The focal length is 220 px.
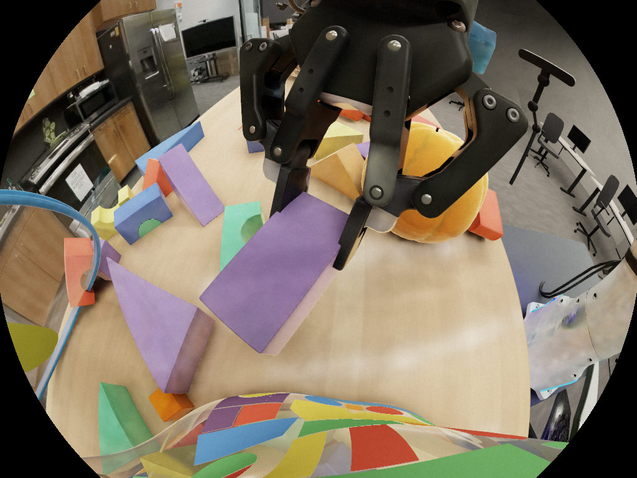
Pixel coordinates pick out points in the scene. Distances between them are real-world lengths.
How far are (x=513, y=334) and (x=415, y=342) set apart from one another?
0.131 meters

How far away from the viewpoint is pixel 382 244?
23.0cm

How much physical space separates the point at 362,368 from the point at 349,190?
0.193 meters

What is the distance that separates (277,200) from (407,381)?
17.3 centimetres

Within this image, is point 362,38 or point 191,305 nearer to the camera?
point 362,38

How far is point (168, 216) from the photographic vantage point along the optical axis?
0.243 meters

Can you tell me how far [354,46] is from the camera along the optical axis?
0.210ft

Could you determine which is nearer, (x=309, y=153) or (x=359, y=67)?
(x=359, y=67)

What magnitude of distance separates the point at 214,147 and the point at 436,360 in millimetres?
436

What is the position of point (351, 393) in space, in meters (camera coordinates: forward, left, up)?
(0.146, -0.026, -0.122)

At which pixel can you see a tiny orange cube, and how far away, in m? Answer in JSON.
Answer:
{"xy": [180, 404], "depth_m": 0.114}

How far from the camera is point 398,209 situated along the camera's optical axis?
0.278 ft

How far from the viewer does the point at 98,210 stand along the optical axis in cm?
20.6

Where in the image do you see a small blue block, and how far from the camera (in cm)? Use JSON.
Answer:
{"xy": [138, 213], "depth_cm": 20.6}

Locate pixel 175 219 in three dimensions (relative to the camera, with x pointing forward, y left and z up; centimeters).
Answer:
(24.6, 18.4, 2.5)

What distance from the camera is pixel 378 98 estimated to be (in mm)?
64

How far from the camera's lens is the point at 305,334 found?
0.175m

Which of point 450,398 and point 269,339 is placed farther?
point 450,398

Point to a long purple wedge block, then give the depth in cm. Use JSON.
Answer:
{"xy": [168, 343], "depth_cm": 12.7}

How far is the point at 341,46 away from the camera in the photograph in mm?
62
